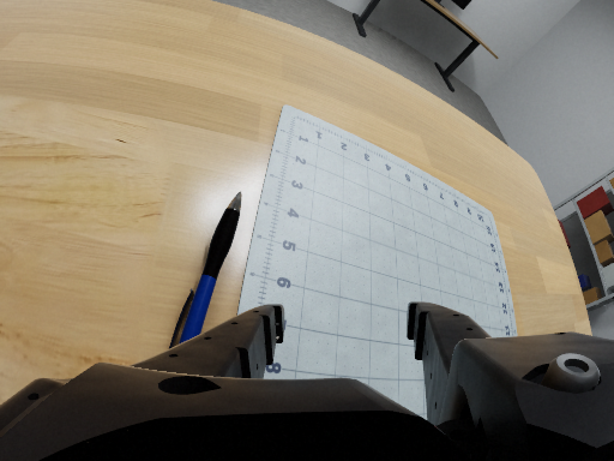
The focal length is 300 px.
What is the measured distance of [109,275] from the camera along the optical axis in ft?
0.45

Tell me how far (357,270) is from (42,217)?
0.680ft

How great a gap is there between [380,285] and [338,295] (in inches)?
1.51

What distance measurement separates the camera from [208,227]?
0.576 ft

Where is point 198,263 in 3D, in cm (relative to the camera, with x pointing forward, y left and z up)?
(16.3, 6.1, -1.9)

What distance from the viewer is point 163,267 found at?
152 millimetres

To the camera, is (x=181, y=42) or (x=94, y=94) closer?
(x=94, y=94)

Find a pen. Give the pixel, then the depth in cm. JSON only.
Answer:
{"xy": [227, 219], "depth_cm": 17.0}

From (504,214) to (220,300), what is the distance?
0.41 m

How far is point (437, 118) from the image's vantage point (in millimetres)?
419

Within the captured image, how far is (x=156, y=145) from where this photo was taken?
183 millimetres

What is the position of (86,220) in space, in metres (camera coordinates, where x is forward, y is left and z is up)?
(0.141, 0.126, 0.006)

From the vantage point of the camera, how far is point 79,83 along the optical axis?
0.17 meters

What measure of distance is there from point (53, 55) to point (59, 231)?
7.24 inches

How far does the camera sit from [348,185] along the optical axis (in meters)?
0.24

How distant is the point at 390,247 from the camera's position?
23.3 cm

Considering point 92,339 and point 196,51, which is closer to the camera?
point 92,339

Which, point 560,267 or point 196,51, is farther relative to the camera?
point 560,267
